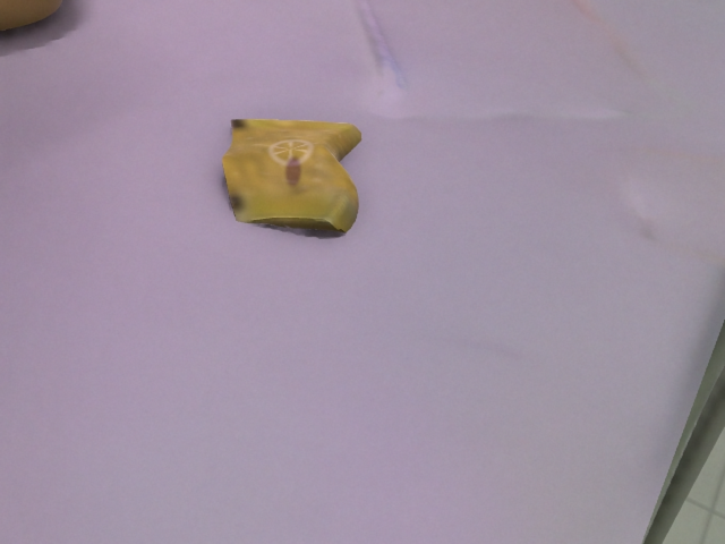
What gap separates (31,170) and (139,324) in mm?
73

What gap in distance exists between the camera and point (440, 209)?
0.273 metres

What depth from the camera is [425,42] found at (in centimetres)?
37.6

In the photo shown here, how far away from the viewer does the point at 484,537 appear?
17.8cm

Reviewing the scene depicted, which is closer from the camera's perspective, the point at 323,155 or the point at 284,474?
the point at 284,474

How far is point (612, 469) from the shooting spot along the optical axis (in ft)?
0.647

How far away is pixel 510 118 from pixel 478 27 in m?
0.085

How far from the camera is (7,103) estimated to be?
285 mm

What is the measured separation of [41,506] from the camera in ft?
0.553

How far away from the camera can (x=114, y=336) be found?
0.682 ft

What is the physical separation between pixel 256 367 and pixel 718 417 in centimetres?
59.1

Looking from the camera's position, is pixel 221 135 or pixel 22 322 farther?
pixel 221 135

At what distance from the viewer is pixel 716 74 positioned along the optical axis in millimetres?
396

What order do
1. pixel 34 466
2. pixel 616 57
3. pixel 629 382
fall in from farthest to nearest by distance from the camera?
pixel 616 57, pixel 629 382, pixel 34 466

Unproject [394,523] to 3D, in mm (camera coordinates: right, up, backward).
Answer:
(6, -48, -177)

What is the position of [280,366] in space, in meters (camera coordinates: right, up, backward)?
(-0.018, -0.021, -0.208)

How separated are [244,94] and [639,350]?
0.159m
